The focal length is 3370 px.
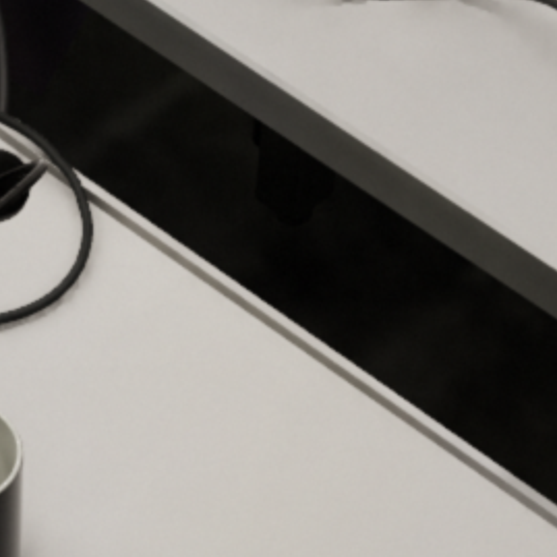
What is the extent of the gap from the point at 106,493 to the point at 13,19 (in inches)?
24.01

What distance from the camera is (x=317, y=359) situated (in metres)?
2.067

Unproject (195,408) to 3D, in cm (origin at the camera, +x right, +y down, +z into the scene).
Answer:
(-5.0, 7.9, 203.4)

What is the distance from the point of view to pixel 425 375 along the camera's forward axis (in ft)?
10.009

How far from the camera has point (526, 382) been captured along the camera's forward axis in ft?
10.022

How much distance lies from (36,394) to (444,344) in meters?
1.087

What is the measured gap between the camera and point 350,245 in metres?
3.155

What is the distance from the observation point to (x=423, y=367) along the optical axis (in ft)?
10.031

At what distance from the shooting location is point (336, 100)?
87.55 inches

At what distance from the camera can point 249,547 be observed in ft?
6.445

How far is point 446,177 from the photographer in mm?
2182

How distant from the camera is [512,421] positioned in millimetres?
3021

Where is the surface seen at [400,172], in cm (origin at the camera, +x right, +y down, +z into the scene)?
(7.8, -6.8, 217.0)

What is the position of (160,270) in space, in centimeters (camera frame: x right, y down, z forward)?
(-7.4, -0.5, 211.0)
